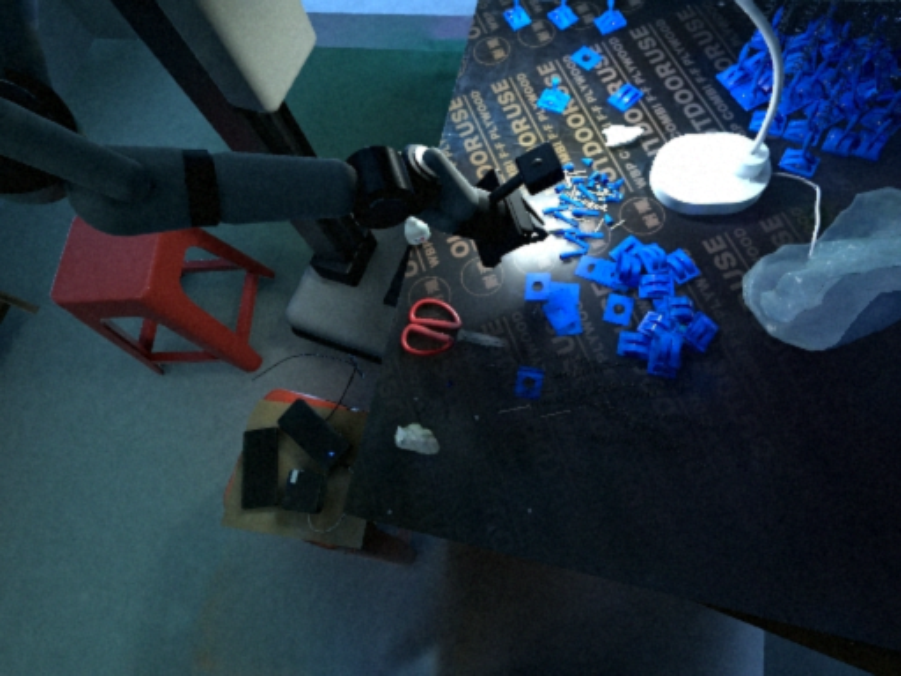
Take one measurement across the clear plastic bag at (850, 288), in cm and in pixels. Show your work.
Real size: about 12.1 cm
Edges: (817, 239), (878, 330)
Apparent size = sqrt((878 - 817)^2 + (330 - 239)^2) = 110 px
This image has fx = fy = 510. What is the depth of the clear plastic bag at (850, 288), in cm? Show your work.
Distance = focal length * real size / apparent size = 510 * 12.1 / 110 = 56.1 cm
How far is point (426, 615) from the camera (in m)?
1.34
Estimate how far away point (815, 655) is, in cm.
99.7
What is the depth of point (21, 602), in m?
1.51
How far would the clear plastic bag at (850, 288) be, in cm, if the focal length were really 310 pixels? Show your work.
Distance = focal length * real size / apparent size = 310 * 12.1 / 110 = 34.1 cm
